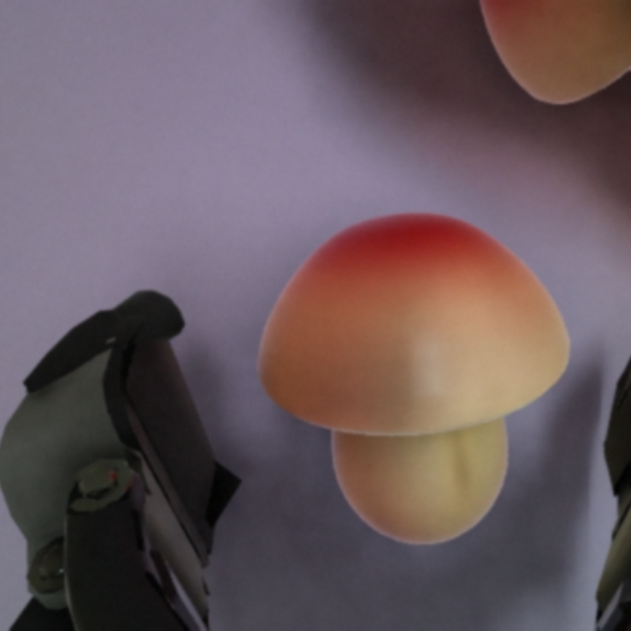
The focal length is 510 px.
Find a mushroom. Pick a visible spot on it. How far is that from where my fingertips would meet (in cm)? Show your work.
Where the fingertips would meet: pixel (404, 338), depth: about 13.1 cm
Mushroom: pixel (393, 333), depth: about 8.6 cm
Ahead = object depth - fingertip depth = 8.6 - 13.1 = -4.5 cm
Right of the fingertips: about -0.4 cm
Down from the fingertips: about -0.3 cm
Total distance = sqrt(ahead^2 + right^2 + down^2) = sqrt((-4.5)^2 + (-0.4)^2 + (-0.3)^2) = 4.5 cm
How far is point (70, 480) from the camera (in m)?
0.080
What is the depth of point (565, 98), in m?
0.118
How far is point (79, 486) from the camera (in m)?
0.072
